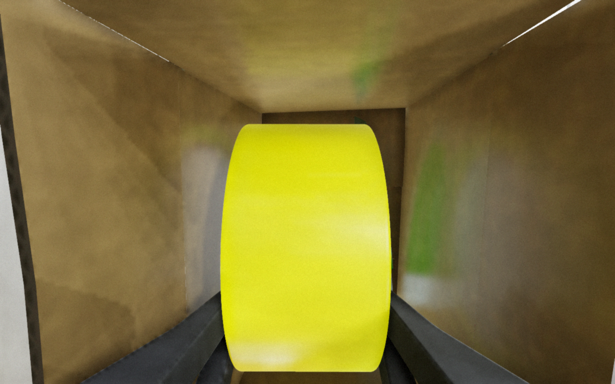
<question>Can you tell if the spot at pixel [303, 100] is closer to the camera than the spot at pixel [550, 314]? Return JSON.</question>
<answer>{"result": false}</answer>
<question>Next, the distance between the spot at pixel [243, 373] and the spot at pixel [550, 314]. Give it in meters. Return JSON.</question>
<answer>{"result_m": 0.145}</answer>
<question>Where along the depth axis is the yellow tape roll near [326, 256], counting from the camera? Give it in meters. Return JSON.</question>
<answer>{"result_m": 0.085}</answer>
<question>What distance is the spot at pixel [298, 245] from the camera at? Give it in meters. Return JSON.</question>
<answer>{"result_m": 0.085}</answer>
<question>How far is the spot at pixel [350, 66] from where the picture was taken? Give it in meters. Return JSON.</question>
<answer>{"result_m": 0.092}</answer>
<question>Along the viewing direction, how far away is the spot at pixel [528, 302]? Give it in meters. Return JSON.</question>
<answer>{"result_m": 0.067}</answer>
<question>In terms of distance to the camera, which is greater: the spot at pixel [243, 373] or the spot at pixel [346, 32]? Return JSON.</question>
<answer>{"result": "spot at pixel [243, 373]"}</answer>
